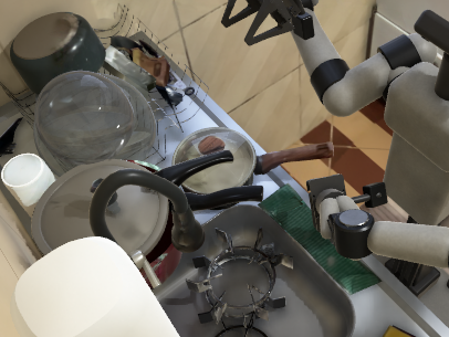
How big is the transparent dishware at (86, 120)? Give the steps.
Real size ≈ 18.5 cm
Opposite edges: (48, 82), (118, 152)
Size in pixels = sqrt((118 - 48)^2 + (152 - 82)^2) = 99 px
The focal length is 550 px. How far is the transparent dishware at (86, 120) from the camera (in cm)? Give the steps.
Distance from the camera = focal length * real size / size in pixels = 550 * 18.5 / 99 = 102.8 cm
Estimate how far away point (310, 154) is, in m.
1.176
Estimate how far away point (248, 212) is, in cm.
125.7
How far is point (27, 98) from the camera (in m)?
1.436
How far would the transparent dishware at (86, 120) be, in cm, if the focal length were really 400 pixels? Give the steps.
Distance from the camera = focal length * real size / size in pixels = 400 * 18.5 / 99 = 74.7 cm
